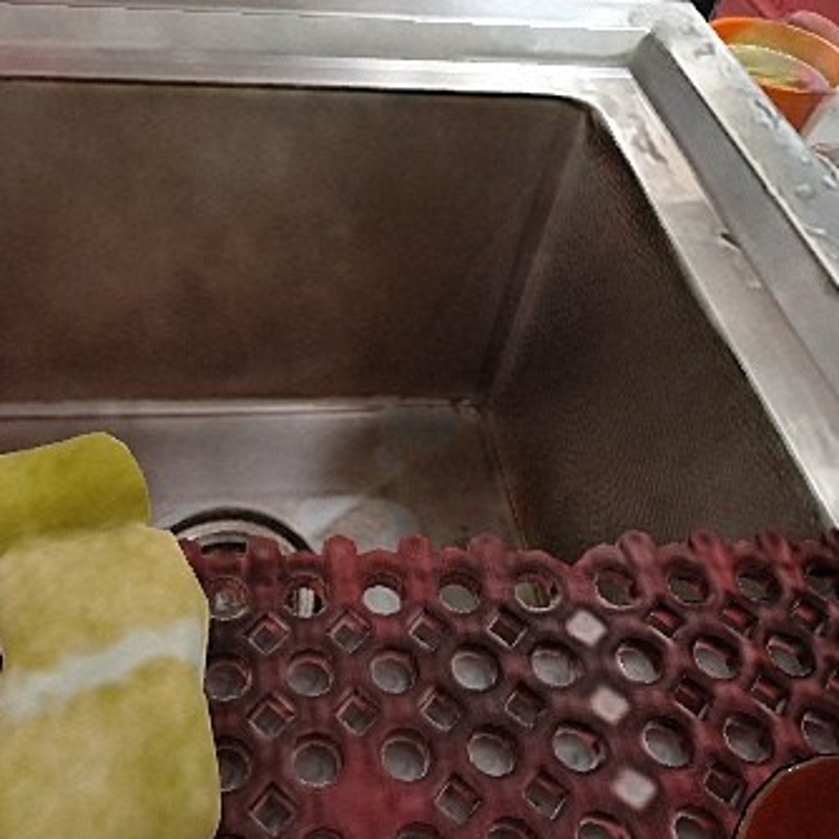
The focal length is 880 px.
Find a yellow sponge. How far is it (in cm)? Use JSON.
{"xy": [149, 797], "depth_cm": 18.1}
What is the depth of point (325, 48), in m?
0.486
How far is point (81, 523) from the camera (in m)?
0.225
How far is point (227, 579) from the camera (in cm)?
25.6
